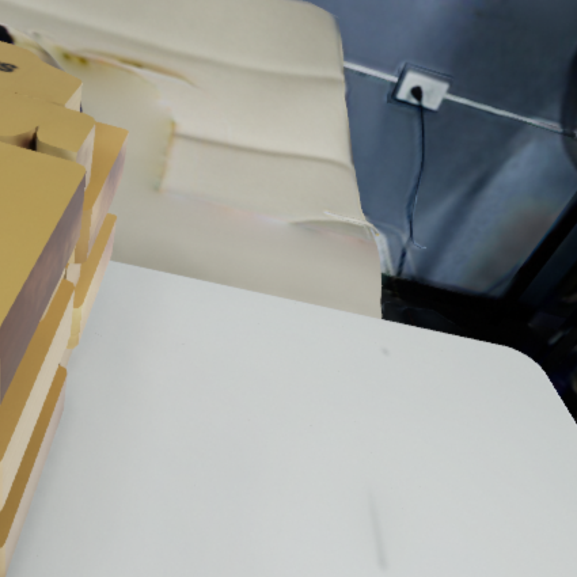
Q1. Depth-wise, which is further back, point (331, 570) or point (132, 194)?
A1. point (132, 194)

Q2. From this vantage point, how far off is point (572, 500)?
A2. 0.374 metres

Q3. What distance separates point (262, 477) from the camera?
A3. 0.303 metres

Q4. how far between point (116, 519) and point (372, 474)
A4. 0.158 metres

